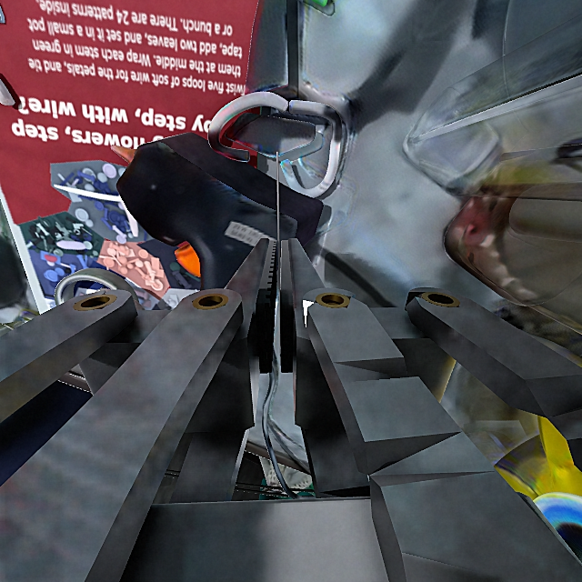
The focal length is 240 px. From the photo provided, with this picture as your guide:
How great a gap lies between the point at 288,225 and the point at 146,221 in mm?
81

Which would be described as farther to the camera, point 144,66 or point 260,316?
point 144,66

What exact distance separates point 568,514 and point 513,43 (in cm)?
22.0

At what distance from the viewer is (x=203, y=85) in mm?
131

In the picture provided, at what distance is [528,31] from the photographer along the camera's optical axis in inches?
4.68

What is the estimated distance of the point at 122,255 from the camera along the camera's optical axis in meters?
0.167

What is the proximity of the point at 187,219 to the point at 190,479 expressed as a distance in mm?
125

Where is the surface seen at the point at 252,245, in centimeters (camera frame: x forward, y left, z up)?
(14.1, 2.3, 2.7)

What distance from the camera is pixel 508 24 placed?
0.419ft

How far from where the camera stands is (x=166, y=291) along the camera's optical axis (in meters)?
0.179

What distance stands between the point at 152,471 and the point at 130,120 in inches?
7.16

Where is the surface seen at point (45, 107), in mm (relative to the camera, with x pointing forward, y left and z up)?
(133, 138, 103)

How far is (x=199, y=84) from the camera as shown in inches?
5.15

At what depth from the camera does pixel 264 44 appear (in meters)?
0.124

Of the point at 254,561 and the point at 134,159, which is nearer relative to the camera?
the point at 254,561

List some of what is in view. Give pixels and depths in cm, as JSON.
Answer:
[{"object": "dark cable", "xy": [266, 435], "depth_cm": 24.4}]

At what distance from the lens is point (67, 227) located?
0.520 ft

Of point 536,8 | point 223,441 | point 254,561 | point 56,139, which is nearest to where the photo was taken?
point 254,561
